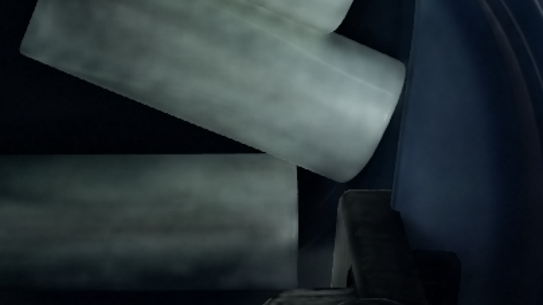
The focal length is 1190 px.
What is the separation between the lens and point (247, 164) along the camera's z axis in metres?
0.272

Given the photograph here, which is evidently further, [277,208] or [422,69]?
[277,208]

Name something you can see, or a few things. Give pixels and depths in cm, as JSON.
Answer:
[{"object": "pale cylinder", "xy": [195, 57], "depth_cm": 24.9}]

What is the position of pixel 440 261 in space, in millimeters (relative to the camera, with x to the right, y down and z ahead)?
(23, 15, 164)

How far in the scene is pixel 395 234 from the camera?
0.508 ft

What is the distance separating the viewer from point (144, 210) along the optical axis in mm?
264

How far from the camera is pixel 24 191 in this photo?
0.265 m

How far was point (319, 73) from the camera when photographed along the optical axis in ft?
0.824

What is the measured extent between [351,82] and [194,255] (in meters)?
0.052

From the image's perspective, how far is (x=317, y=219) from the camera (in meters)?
0.293

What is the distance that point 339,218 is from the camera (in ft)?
0.551

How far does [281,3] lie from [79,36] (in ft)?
0.140

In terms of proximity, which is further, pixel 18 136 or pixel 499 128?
pixel 18 136

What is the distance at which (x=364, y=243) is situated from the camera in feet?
0.499

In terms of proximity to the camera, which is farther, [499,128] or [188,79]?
[188,79]

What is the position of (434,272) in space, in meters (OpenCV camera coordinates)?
(0.022, 0.016, 0.164)

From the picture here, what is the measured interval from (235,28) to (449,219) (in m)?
0.098
